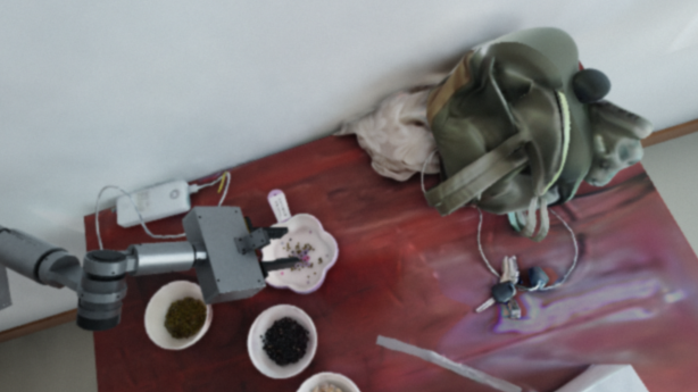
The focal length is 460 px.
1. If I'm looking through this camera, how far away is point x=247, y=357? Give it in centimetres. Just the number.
84.7
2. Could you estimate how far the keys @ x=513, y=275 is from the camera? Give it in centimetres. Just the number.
82.4
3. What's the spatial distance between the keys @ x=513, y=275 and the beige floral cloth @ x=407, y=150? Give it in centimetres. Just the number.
29.4
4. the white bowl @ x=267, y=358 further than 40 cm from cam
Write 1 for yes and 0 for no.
1
